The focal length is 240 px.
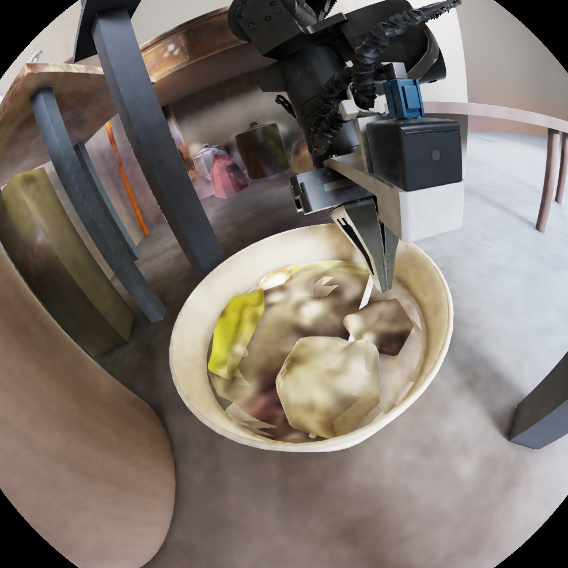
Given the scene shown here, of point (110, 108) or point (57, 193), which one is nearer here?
point (110, 108)

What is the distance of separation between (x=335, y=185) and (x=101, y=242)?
1.275ft

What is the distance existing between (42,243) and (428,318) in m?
0.53

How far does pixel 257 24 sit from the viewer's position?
0.325 ft

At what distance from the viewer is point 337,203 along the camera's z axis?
142mm

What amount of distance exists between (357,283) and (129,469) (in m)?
0.28

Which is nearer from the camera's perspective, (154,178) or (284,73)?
(284,73)

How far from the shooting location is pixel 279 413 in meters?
0.14

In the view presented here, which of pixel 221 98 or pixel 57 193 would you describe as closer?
pixel 57 193

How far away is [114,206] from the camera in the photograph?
0.81m

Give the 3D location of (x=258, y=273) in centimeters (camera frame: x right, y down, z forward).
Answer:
(-2.8, -1.2, 26.4)

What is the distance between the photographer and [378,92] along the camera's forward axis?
0.372ft

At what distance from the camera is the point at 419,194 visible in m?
0.07

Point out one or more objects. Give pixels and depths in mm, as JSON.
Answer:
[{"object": "pale beige chunk", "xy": [334, 396], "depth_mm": 119}, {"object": "yellow peelings", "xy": [231, 345], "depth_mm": 190}, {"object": "dark food scrap", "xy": [386, 333], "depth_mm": 158}]

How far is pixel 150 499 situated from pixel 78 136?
0.88m

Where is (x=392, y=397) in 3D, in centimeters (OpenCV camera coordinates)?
(6.8, 7.1, 13.0)

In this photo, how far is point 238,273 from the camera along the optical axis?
0.25 metres

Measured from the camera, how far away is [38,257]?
0.27 metres
